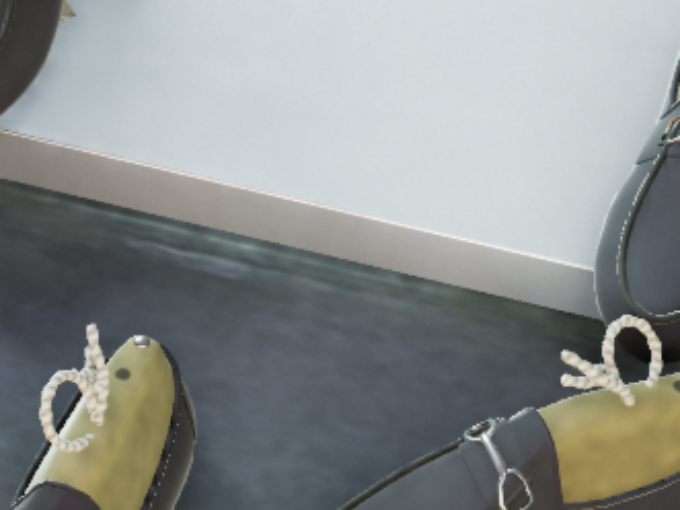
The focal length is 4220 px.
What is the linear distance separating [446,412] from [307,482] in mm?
81

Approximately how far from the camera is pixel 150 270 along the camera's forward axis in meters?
2.12

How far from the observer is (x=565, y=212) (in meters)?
2.11

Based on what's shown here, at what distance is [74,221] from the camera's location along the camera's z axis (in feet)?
7.02

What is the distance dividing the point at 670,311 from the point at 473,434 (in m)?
0.12

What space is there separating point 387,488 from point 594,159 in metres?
0.24

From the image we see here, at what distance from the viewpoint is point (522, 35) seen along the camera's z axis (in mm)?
2181

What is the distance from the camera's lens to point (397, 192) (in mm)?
2112

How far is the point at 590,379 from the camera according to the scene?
195.9 cm

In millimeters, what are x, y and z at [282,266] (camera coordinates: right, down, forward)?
(-29, 6, 2127)

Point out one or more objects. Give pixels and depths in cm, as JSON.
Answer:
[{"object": "black shoe", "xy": [105, 463], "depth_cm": 194.3}]

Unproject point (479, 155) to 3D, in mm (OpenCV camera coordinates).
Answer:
(70, -50, 2129)

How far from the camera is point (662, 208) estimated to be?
6.723ft

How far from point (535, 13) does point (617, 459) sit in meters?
0.31

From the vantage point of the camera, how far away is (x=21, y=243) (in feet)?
6.99
